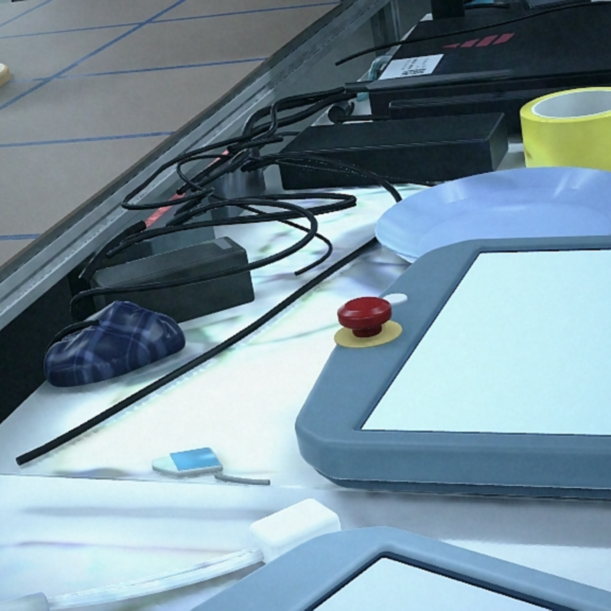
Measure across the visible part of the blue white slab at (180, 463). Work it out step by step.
Real size ≈ 3.9 cm
Endpoints: (152, 467), (218, 458)
Size in the image = √((218 − 152)² + (467 − 458)²) = 67 px
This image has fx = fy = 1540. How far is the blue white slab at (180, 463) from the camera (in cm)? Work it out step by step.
Distance from the camera = focal length × real size ÷ size in the image = 1540 × 3.9 ÷ 67 = 89.6 cm
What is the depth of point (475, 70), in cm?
143.0
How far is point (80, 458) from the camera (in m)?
0.931
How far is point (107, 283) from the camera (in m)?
1.090
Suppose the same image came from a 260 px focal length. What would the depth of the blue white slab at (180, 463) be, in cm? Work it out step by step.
Distance from the camera = focal length × real size ÷ size in the image = 260 × 3.9 ÷ 67 = 15.1 cm
